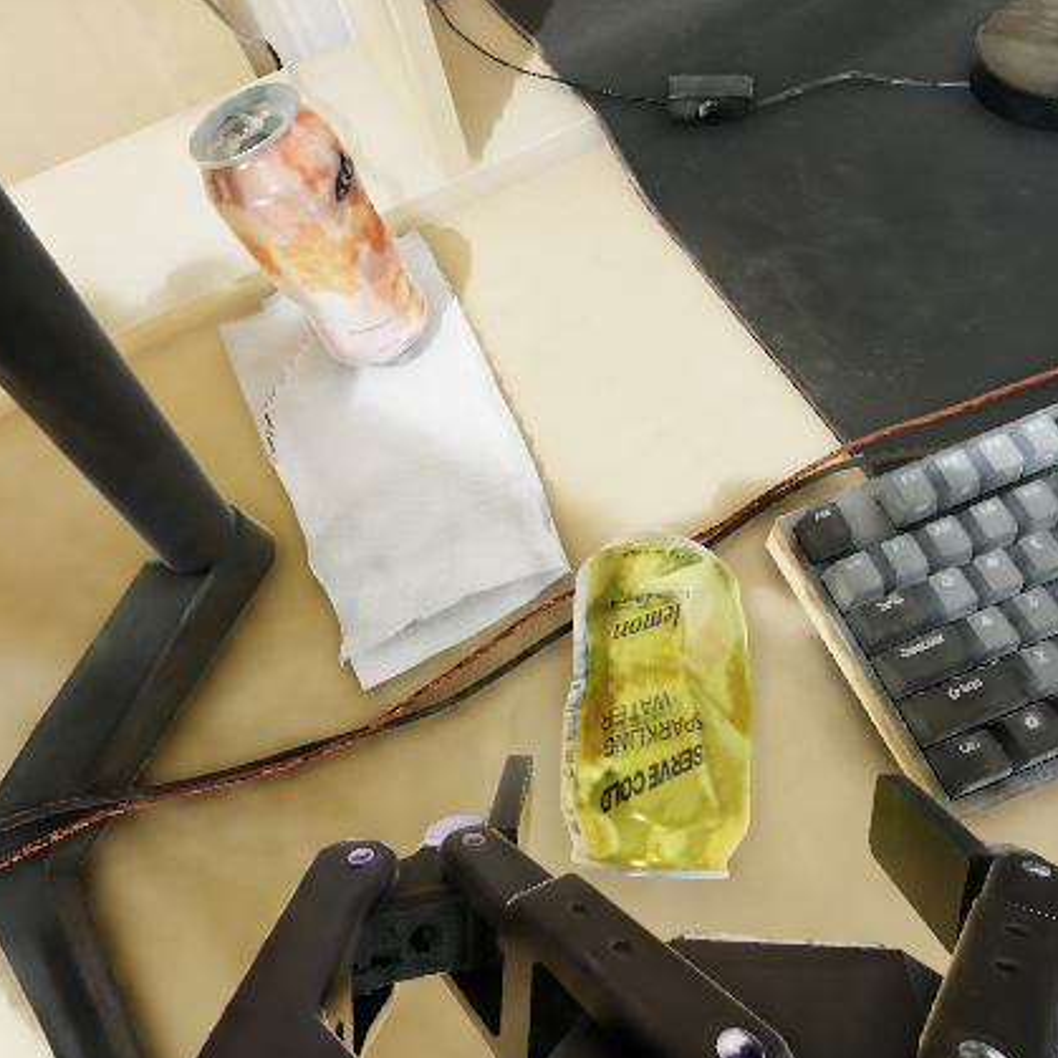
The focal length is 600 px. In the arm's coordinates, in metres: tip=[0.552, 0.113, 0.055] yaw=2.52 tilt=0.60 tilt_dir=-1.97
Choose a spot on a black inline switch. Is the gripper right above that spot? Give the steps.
Black inline switch: pixel (705, 104)
Going straight down, the gripper lands at: (691, 787)
Gap right in the picture ~ 0.025 m
Gap up in the picture ~ 0.436 m
Picture right, in the arm's axes = (cos(yaw), sin(yaw)) = (cos(2.52), sin(2.52)) = (-0.813, 0.582)
Picture up, in the arm's axes = (-sin(yaw), cos(yaw)) = (-0.582, -0.813)
Move = gap right * picture right + gap up * picture up = 0.025 * (-0.813, 0.582) + 0.436 * (-0.582, -0.813) = (-0.274, -0.340) m
Target = tip + move = (0.552, 0.113) + (-0.274, -0.340) = (0.278, -0.227) m
Distance to move = sqrt((-0.274)**2 + (-0.340)**2) = 0.437 m
Lined up (within 0.02 m)? 0.437 >= 0.02, so no
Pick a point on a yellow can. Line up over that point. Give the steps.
Yellow can: pixel (683, 751)
Going straight down, the gripper lands at: (691, 787)
Gap right in the picture ~ -0.003 m
Gap up in the picture ~ 0.010 m
Picture right, in the arm's axes = (cos(yaw), sin(yaw)) = (cos(2.52), sin(2.52)) = (-0.813, 0.582)
Picture up, in the arm's axes = (-sin(yaw), cos(yaw)) = (-0.582, -0.813)
Move = gap right * picture right + gap up * picture up = -0.003 * (-0.813, 0.582) + 0.010 * (-0.582, -0.813) = (-0.003, -0.010) m
Target = tip + move = (0.552, 0.113) + (-0.003, -0.010) = (0.549, 0.103) m
Distance to move = sqrt((-0.003)**2 + (-0.010)**2) = 0.010 m
Lined up to begin with (within 0.02 m)? 0.010 < 0.02, so yes
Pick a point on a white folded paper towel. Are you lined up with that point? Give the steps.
White folded paper towel: pixel (458, 498)
Going straight down, the gripper lands at: (691, 787)
Gap right in the picture ~ -0.111 m
Gap up in the picture ~ 0.144 m
Picture right, in the arm's axes = (cos(yaw), sin(yaw)) = (cos(2.52), sin(2.52)) = (-0.813, 0.582)
Picture up, in the arm's axes = (-sin(yaw), cos(yaw)) = (-0.582, -0.813)
Move = gap right * picture right + gap up * picture up = -0.111 * (-0.813, 0.582) + 0.144 * (-0.582, -0.813) = (0.006, -0.182) m
Target = tip + move = (0.552, 0.113) + (0.006, -0.182) = (0.558, -0.069) m
Distance to move = sqrt(0.006**2 + (-0.182)**2) = 0.182 m
Lined up (within 0.02 m)? 0.182 >= 0.02, so no
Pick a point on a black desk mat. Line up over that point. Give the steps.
Black desk mat: pixel (892, 314)
Going straight down, the gripper lands at: (691, 787)
Gap right in the picture ~ 0.118 m
Gap up in the picture ~ 0.257 m
Picture right, in the arm's axes = (cos(yaw), sin(yaw)) = (cos(2.52), sin(2.52)) = (-0.813, 0.582)
Picture up, in the arm's axes = (-sin(yaw), cos(yaw)) = (-0.582, -0.813)
Move = gap right * picture right + gap up * picture up = 0.118 * (-0.813, 0.582) + 0.257 * (-0.582, -0.813) = (-0.246, -0.140) m
Target = tip + move = (0.552, 0.113) + (-0.246, -0.140) = (0.306, -0.027) m
Distance to move = sqrt((-0.246)**2 + (-0.140)**2) = 0.283 m
Lined up to begin with (within 0.02 m)? 0.283 >= 0.02, so no
